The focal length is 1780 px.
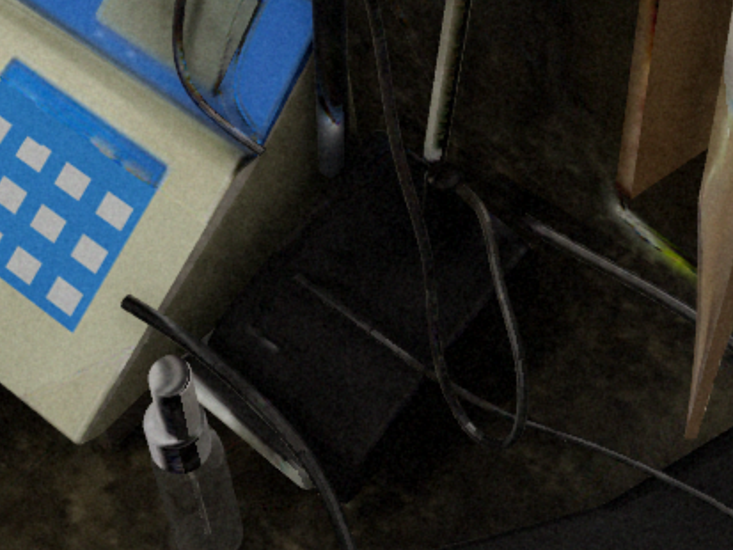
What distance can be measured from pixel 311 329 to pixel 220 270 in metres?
0.047

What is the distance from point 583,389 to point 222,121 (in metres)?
0.178

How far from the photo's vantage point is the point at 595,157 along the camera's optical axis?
0.700 meters

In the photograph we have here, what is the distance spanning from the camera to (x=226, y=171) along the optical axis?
644mm

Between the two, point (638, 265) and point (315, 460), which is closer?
point (315, 460)

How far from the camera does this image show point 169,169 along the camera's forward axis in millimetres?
654

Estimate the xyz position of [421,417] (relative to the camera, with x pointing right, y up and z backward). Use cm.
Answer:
(2.0, -5.2, -64.5)

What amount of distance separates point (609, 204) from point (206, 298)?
169 mm

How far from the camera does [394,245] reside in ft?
2.138

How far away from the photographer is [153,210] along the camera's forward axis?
0.654 meters

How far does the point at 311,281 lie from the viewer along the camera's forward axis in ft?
2.141

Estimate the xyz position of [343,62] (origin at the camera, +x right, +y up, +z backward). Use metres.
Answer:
(-0.008, 0.076, -0.636)

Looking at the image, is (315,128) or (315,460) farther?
(315,128)

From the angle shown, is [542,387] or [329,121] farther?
[542,387]

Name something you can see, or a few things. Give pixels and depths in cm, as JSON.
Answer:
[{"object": "clear spray bottle", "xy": [210, 524], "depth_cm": 63.1}]

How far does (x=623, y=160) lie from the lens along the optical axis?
0.242 m

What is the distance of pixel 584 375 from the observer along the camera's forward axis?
69.7 centimetres

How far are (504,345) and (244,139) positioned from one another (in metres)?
0.144
